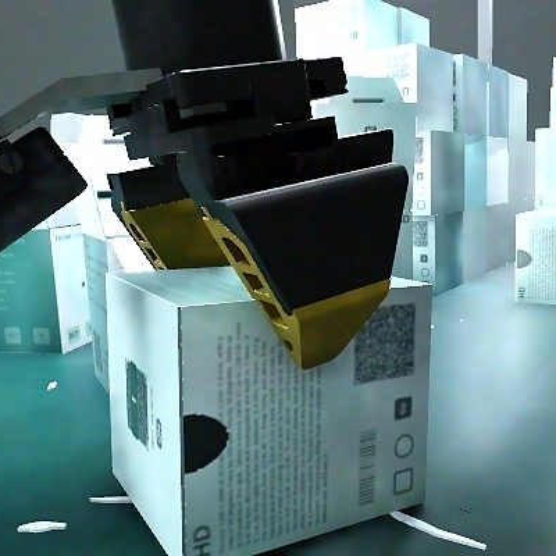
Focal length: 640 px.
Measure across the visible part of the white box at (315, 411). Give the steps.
True size ≈ 12.6 cm
Edges: (109, 411), (428, 411)
Size in the image = 428 − 109 = 319 px
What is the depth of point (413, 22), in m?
0.865
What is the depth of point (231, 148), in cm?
18.0
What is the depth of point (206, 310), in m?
0.195
